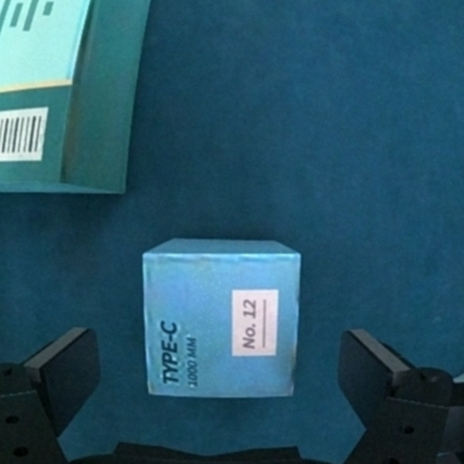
<question>how far away is the small light blue box @ column 231, row 286 from the camera in this shot
[a] 0.076m [b] 0.143m</question>
<answer>b</answer>
<question>Does the width of the small light blue box @ column 231, row 286 exceed 0.03m?
[a] No [b] Yes</question>
<answer>b</answer>
